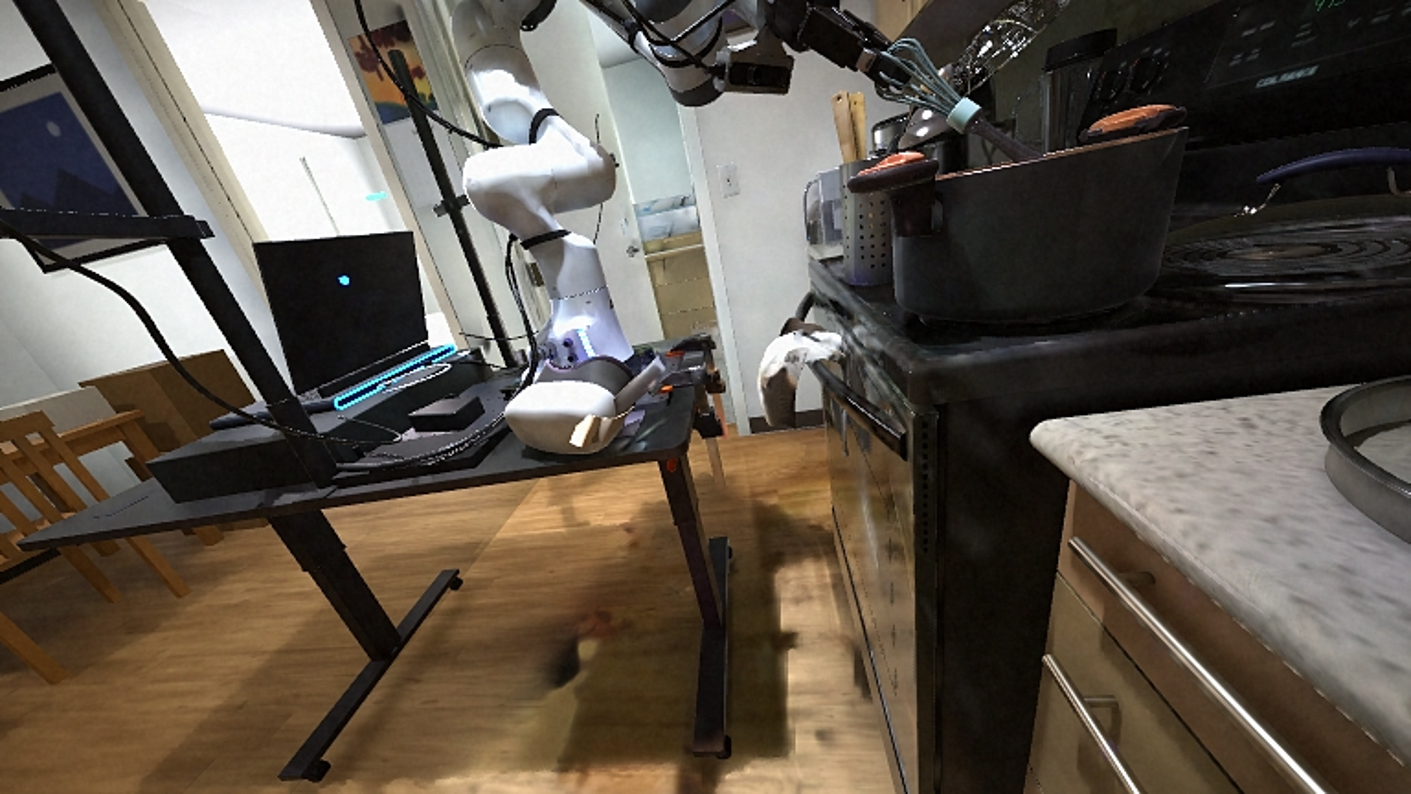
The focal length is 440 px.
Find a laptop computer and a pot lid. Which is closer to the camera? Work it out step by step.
Laptop computer: at (348, 298), depth: about 85.3 cm
Pot lid: at (1277, 249), depth: about 36.5 cm
Comparison: 36.5 < 85.3
Answer: pot lid
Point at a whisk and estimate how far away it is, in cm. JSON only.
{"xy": [974, 118], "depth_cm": 42.7}
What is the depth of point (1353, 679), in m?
0.159
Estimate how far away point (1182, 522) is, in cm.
22.9
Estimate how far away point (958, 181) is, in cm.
36.6
